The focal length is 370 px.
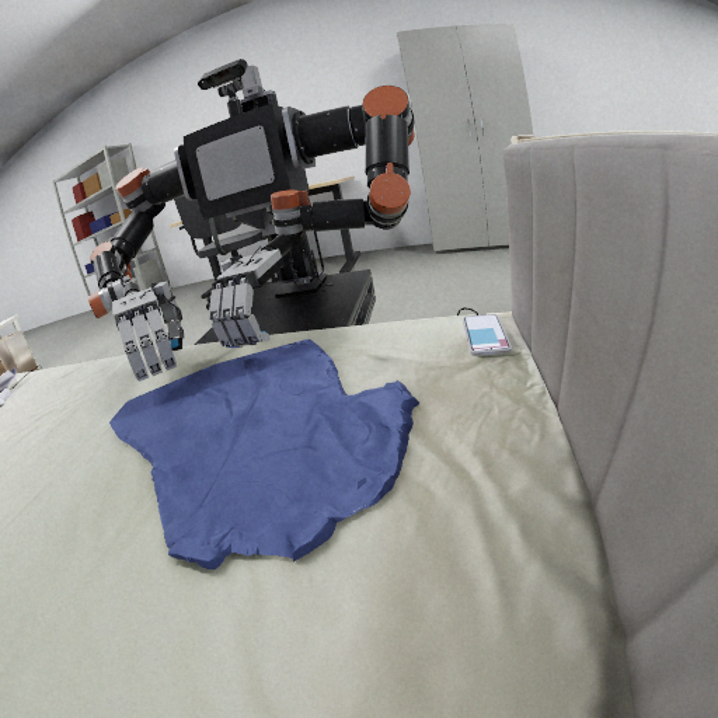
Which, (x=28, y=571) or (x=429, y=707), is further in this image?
(x=28, y=571)

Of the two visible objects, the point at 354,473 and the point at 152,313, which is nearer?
the point at 354,473

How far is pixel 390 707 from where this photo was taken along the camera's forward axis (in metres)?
0.193

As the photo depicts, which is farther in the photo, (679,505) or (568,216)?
(568,216)

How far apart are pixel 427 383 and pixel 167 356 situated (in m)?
0.501

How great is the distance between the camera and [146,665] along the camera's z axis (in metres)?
0.230

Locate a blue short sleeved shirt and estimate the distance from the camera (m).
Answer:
[234, 438], 0.511 m

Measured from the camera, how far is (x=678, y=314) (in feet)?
0.545

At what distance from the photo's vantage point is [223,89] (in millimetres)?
855

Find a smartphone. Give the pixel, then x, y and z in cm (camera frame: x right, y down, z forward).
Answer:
(488,341), at (23.2, -3.1, 63.2)

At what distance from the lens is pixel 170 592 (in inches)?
12.17

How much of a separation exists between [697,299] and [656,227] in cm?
6.4

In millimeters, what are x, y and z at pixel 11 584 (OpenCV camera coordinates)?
(-506, 328, 291)

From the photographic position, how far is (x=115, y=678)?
211 mm

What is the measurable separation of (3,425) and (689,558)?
4.660 feet

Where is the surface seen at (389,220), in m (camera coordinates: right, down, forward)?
(0.069, -0.317, 0.805)

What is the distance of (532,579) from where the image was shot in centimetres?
26.4

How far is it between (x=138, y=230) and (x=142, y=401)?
697 mm

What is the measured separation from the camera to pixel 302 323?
1084 millimetres
